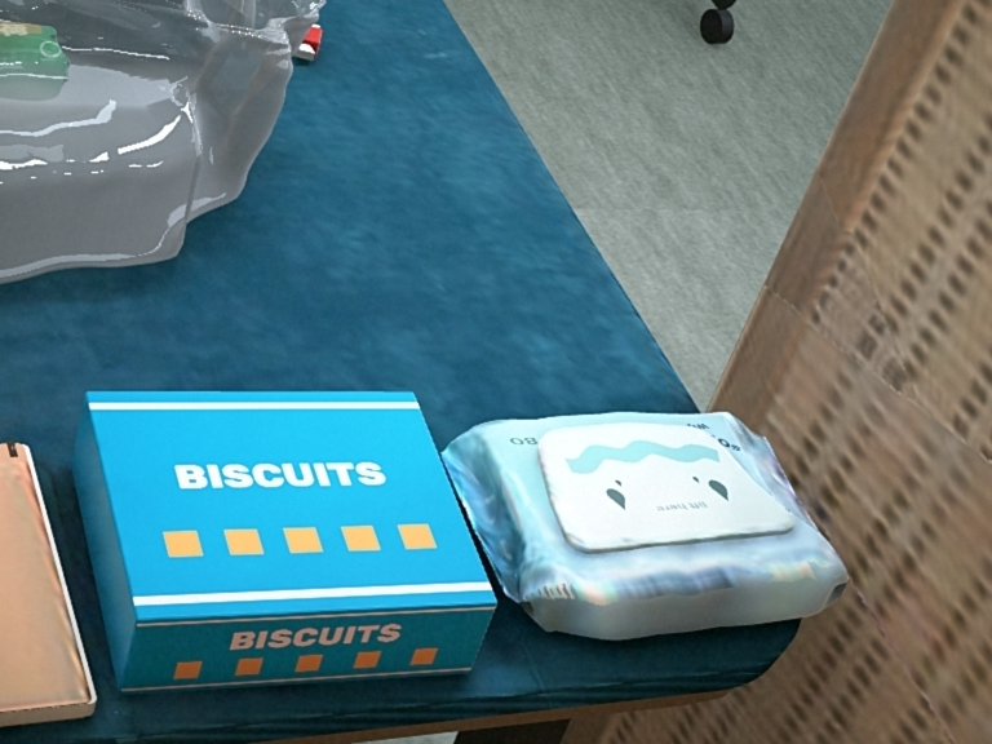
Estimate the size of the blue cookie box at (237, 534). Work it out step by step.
Physical span ≈ 16.7 cm
Endpoints: (87, 544), (464, 520)
Apparent span = √((464 - 87)² + (544 - 520)²) = 378 px
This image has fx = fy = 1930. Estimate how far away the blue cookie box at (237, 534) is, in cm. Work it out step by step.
Distance = focal length · physical span / apparent span = 1930 · 16.7 / 378 = 85.3 cm
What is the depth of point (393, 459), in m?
0.893
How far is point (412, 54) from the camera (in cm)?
127.8
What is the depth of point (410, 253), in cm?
110.4
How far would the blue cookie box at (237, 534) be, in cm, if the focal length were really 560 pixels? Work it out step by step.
Distance = focal length · physical span / apparent span = 560 · 16.7 / 378 = 24.7 cm
